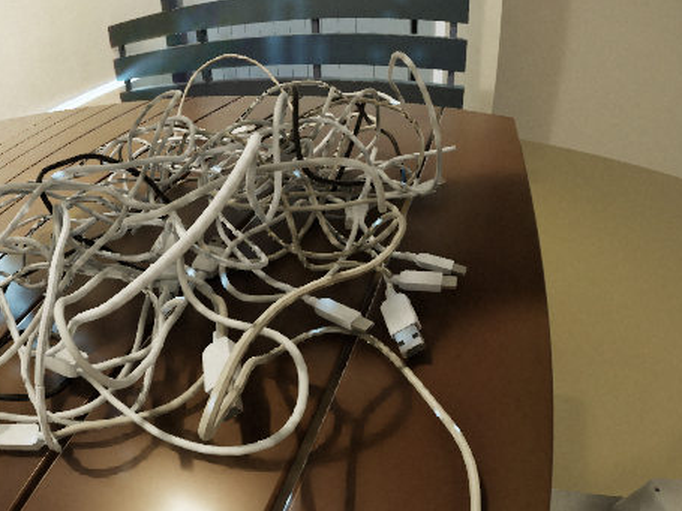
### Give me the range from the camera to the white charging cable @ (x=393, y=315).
approximately 14.8 cm

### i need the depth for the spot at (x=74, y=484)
approximately 9.6 cm

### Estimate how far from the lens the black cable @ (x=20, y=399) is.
approximately 10.7 cm

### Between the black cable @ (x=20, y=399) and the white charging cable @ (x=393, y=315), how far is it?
approximately 15.2 cm

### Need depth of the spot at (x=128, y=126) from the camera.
approximately 41.4 cm

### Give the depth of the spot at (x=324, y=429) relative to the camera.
approximately 12.0 cm

